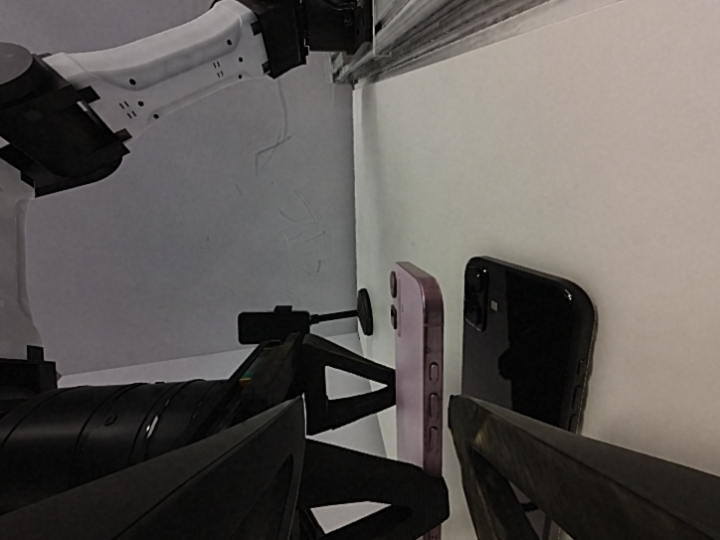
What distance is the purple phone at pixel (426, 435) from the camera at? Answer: 9.7 centimetres.
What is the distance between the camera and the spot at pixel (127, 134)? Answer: 25.1 centimetres.
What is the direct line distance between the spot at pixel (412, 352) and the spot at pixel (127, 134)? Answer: 34.2 centimetres.
